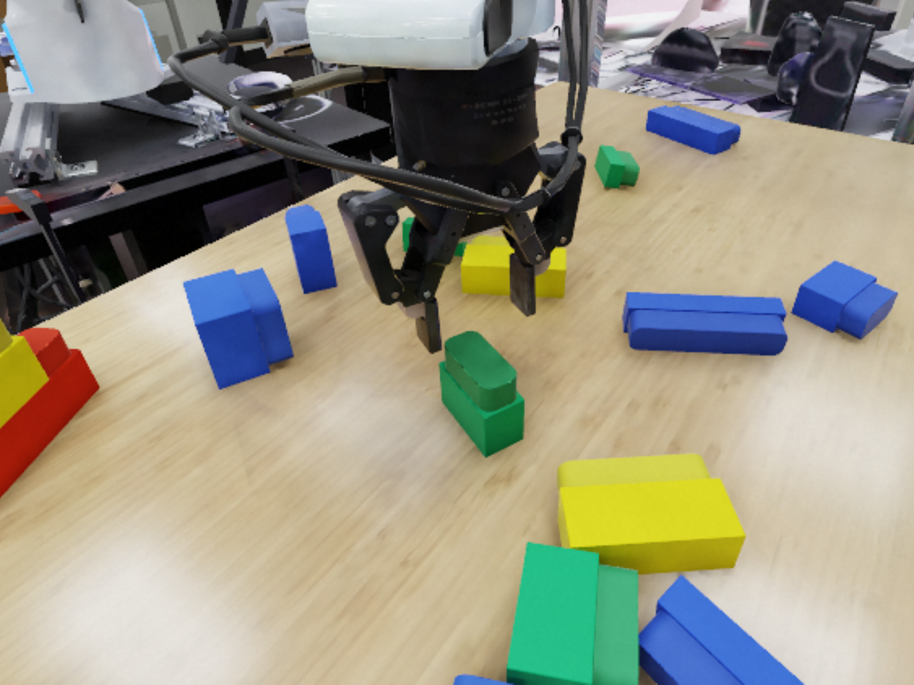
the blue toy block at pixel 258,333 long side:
8.7 cm
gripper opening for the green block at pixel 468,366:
8.4 cm
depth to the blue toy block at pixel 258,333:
44.9 cm
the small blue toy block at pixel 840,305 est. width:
7.4 cm
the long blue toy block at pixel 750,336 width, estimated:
4.7 cm
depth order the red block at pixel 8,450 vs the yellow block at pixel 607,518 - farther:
the red block
